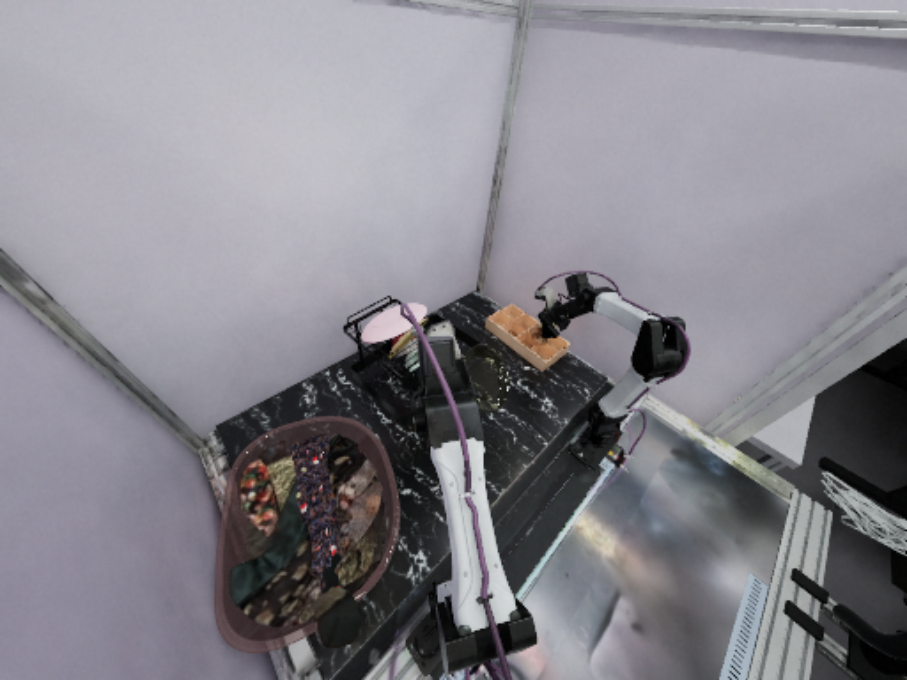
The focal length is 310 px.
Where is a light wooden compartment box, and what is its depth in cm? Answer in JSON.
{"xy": [503, 321], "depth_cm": 132.2}
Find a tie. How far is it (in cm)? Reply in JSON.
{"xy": [339, 615], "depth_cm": 52.7}
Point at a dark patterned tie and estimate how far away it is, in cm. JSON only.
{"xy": [312, 498], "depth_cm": 69.1}
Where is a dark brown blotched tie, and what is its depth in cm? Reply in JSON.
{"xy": [263, 608], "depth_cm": 56.8}
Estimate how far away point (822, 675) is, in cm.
118.5
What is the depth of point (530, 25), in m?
0.889
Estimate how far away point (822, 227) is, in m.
0.663
